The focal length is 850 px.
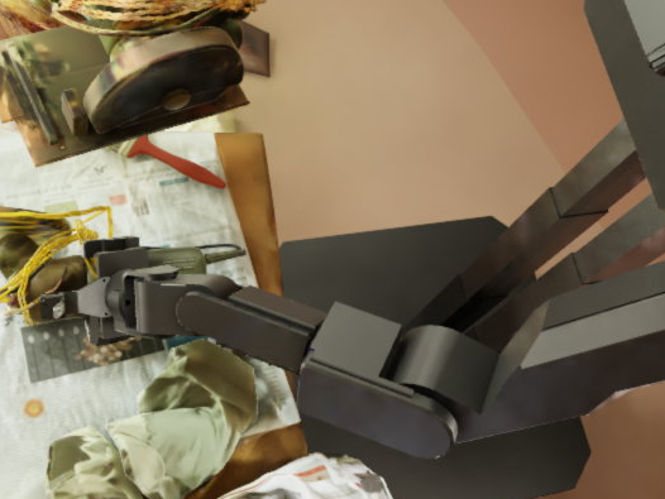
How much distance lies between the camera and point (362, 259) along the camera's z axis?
1.796m

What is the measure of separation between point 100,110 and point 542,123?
1.625 metres

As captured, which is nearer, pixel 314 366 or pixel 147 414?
pixel 314 366

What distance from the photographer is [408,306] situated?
70.03 inches

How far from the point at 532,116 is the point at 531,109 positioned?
2.4 centimetres

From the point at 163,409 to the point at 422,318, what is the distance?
0.685 meters

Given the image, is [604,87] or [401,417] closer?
[401,417]

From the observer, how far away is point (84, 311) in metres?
0.976

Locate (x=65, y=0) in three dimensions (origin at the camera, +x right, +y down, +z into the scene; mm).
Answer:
(-303, -282, 962)

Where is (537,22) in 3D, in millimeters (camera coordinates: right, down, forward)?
(602, -666, 2467)

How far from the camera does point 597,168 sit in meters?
1.017

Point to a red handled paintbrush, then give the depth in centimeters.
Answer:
[143,142], 120.7 centimeters

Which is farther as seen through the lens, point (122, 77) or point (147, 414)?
point (147, 414)

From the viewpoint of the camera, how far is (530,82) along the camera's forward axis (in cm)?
237.7

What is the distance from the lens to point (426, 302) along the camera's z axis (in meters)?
1.791

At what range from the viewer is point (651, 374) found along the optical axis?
0.708 meters

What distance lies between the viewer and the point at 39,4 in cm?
203.7

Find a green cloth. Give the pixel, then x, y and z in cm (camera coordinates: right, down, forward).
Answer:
(166,455), at (-19.0, 23.6, 97.8)

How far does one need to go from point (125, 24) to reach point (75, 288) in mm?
325
